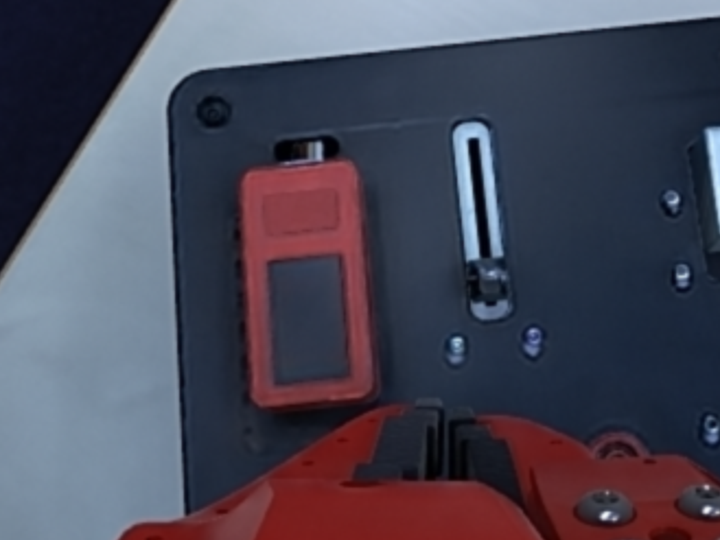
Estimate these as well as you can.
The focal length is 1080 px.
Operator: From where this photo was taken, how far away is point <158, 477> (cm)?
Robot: about 31.0 cm
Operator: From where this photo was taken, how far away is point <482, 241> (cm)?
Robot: about 23.2 cm
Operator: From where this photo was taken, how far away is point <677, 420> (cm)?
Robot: about 21.7 cm
